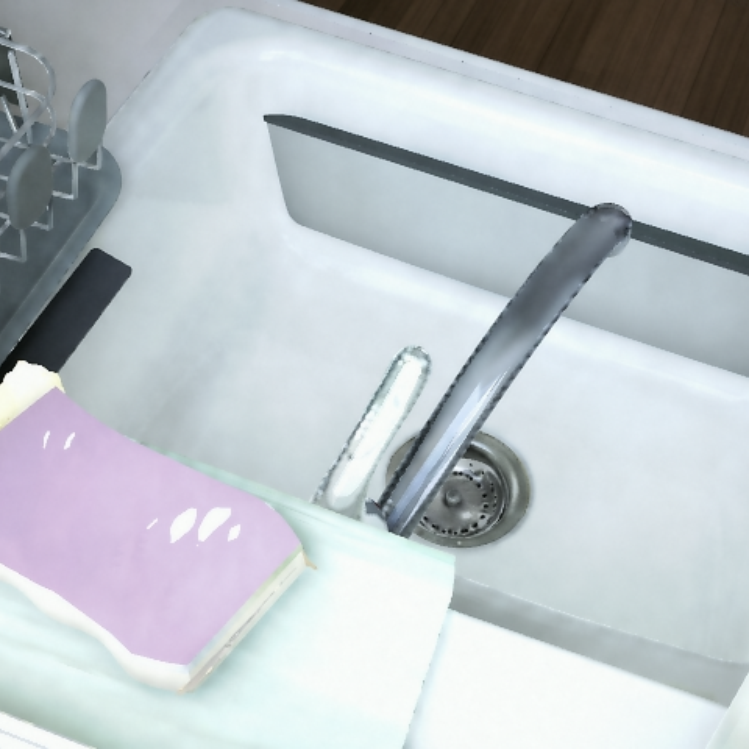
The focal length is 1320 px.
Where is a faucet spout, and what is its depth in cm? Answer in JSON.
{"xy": [546, 291], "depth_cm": 71.3}
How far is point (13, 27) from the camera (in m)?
1.03
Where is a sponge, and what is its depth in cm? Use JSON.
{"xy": [184, 599], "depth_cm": 42.8}
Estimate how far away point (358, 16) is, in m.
2.52
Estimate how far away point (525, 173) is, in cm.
102.5
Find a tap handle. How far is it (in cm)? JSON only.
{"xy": [390, 412], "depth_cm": 60.4}
